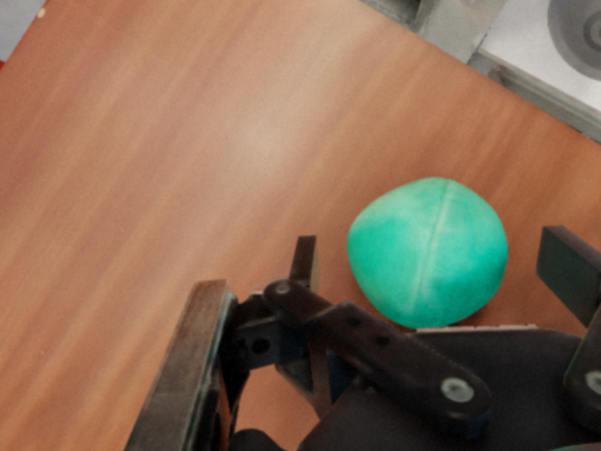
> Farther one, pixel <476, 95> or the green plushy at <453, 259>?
Pixel <476, 95>.
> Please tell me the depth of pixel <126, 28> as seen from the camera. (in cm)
21.9cm.
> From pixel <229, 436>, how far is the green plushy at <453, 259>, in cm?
8.8cm.
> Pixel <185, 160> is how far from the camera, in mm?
212mm.
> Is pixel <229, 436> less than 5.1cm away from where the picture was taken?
No.
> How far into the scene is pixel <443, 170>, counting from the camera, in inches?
7.7in.
